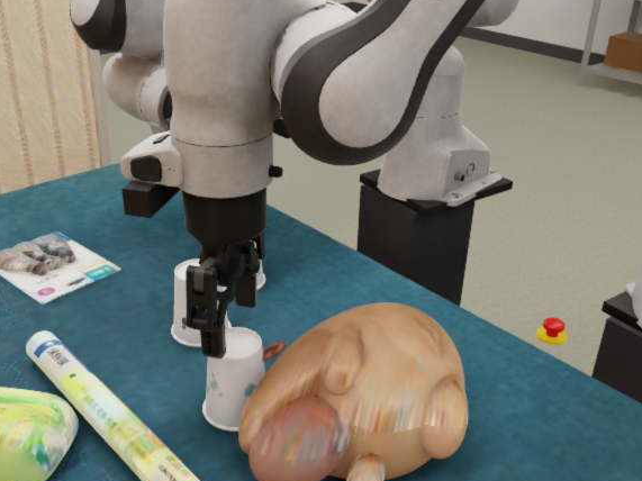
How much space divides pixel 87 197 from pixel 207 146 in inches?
27.83

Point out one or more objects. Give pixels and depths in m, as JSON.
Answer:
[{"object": "tan plush toy", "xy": [341, 379], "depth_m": 0.681}]

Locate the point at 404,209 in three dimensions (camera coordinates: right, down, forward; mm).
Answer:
(137, -51, 1230)

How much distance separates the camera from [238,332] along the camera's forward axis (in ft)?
2.50

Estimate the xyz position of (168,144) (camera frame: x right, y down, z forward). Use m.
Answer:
(-0.131, -0.082, 0.631)

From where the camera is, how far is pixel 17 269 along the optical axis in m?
1.01

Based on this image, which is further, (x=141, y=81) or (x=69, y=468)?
(x=141, y=81)

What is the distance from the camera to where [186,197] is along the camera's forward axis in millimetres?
643

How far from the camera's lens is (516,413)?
78.6cm

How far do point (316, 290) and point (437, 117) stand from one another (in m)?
0.37

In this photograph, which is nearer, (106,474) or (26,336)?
(106,474)

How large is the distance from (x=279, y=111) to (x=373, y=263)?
475mm

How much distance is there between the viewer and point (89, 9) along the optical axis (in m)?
0.92

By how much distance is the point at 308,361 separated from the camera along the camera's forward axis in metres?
0.70

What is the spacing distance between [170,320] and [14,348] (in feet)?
0.61

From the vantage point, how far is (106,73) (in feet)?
3.44

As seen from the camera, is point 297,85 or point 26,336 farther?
point 26,336

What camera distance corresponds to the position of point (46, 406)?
0.70 meters
